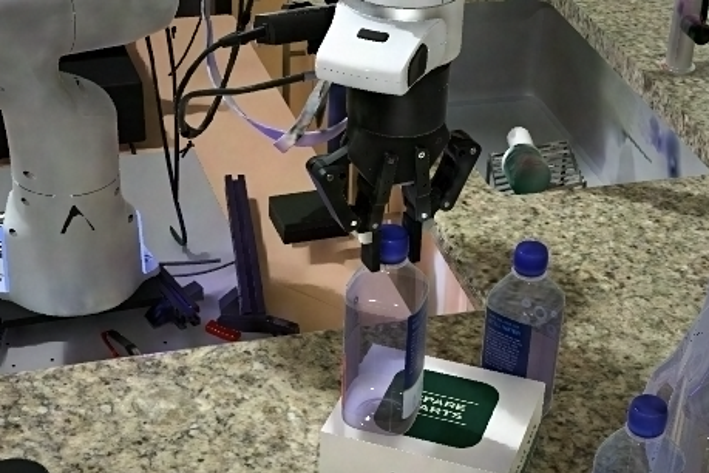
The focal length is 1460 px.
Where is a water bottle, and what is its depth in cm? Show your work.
Location: (524, 347)
Edges: (483, 337), (559, 346)
Span in pixels = sqrt((559 - 483)**2 + (346 - 337)**2) = 77 px
Real span ~ 7.0 cm
Depth = focal length * real span / span in pixels = 1460 * 7.0 / 77 = 132.7 cm
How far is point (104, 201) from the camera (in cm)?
153.2
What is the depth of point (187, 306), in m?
1.62
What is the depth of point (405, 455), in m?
1.21
